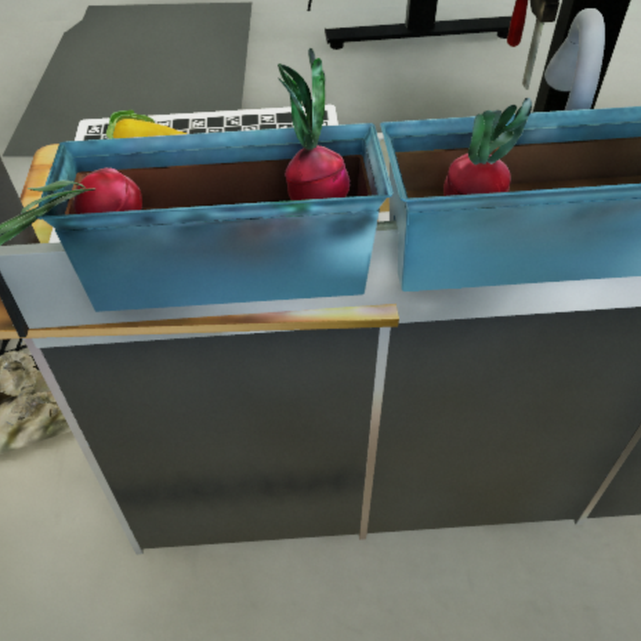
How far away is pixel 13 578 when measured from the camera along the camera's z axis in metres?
1.04

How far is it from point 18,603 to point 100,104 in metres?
1.33

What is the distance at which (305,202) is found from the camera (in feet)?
1.58

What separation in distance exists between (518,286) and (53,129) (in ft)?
5.04

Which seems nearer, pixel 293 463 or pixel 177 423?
pixel 177 423

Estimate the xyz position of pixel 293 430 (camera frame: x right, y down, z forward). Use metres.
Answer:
(-0.034, 0.128, 0.817)

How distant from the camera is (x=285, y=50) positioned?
202.9cm

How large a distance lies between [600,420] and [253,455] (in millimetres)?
428

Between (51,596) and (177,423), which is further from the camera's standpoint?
(51,596)

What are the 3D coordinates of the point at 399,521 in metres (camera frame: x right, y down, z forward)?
(0.116, 0.297, 1.049)

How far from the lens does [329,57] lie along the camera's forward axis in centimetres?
200.0

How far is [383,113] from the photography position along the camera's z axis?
181.0 centimetres

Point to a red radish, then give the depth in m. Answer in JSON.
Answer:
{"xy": [101, 196], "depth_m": 0.498}

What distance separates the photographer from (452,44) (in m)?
2.04

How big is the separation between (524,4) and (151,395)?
0.73 meters

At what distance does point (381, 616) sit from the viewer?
3.351 feet

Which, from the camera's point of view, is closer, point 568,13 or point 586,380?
point 586,380

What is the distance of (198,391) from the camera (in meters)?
0.74
